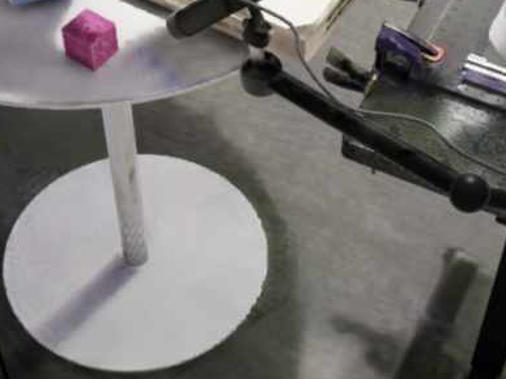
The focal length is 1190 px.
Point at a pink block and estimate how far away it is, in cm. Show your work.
Location: (96, 43)
Edges: (69, 57), (111, 21)
Size in the image = √((111 − 69)² + (57 − 21)²) = 55 px
Real size ≈ 8.2 cm
Distance from the camera = focal length × real size ÷ size in the image = 1190 × 8.2 ÷ 55 = 177.4 cm
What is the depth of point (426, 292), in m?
2.78
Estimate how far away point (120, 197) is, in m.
2.54
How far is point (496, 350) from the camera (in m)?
2.51
